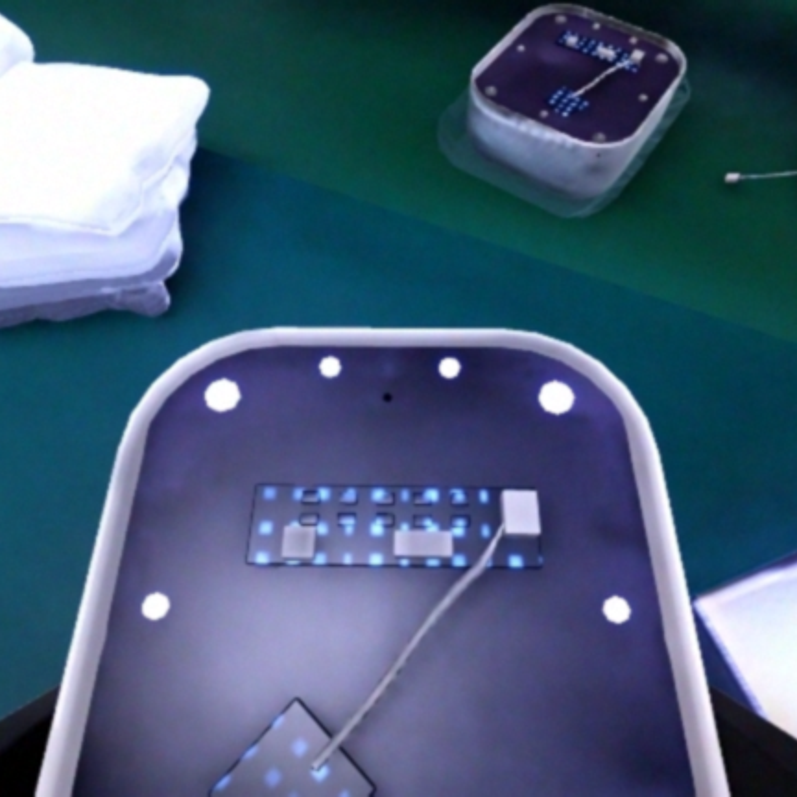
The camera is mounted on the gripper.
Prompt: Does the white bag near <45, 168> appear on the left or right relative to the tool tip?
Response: That's left.

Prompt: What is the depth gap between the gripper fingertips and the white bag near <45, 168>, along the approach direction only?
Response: That'd be 178 millimeters.

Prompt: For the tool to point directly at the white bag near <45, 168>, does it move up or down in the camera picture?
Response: In the picture, up.

